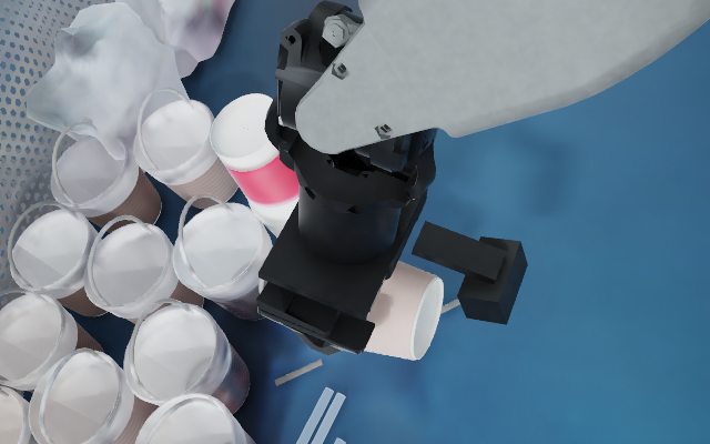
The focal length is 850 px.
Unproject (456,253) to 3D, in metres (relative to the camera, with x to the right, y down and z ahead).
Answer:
(0.056, 0.017, 0.465)

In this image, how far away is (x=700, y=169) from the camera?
617 mm

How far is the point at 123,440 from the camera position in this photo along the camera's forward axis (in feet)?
1.98

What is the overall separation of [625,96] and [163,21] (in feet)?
1.37

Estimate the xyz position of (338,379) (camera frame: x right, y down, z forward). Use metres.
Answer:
(-0.012, 0.116, 0.625)

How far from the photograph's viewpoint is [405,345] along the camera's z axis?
52.2cm

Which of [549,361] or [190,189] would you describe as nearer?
[549,361]

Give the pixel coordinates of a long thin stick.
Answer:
(322, 432)

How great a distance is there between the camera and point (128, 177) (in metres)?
0.70

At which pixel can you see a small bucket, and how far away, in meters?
(230,248), 0.681 meters

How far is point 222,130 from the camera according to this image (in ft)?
1.90

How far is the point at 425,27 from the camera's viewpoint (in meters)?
0.32

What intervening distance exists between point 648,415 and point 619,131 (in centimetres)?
22.5

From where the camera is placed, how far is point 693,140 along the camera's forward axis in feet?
2.07

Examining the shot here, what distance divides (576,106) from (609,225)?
115mm

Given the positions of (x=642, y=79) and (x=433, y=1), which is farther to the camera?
(x=642, y=79)

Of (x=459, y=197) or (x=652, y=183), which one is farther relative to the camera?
(x=459, y=197)

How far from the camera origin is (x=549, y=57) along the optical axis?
1.005 ft

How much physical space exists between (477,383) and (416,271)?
0.352ft
